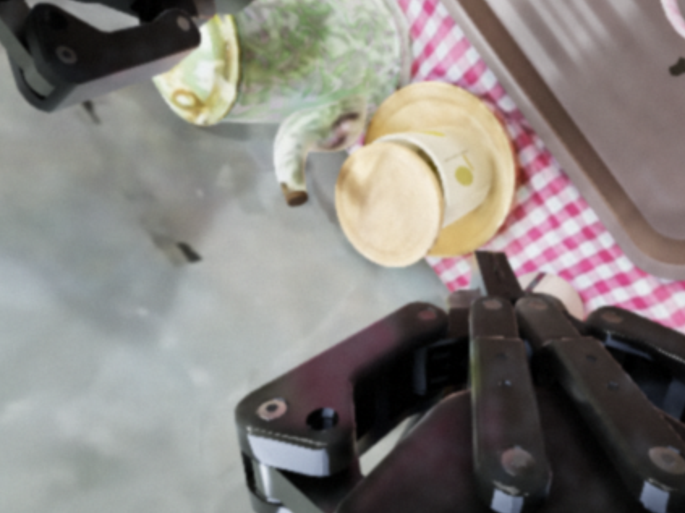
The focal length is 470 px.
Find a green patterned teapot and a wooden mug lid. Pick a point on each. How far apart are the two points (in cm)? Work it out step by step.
Green patterned teapot: at (348, 49), depth ≈ 36.7 cm
Wooden mug lid: at (379, 175), depth ≈ 35.6 cm
Offset across the image ≈ 10.5 cm
Depth offset = 36.7 - 35.6 = 1.1 cm
Total distance = √(offset across the image² + depth offset²) = √(10.5² + 1.1²) = 10.6 cm
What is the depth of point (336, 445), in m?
0.083
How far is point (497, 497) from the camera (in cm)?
7.1
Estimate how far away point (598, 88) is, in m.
0.353
